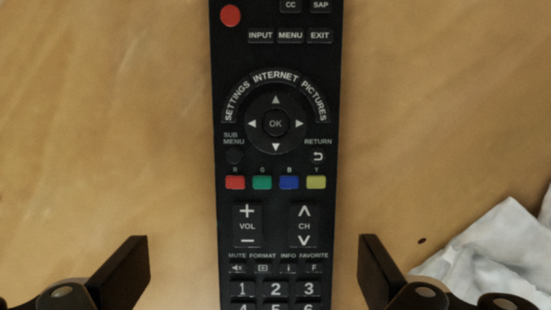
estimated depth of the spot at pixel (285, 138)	0.131 meters
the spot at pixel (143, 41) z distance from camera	0.151 meters
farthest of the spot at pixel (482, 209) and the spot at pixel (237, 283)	The spot at pixel (482, 209)
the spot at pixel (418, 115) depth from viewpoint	0.157 meters
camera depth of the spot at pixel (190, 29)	0.149 meters
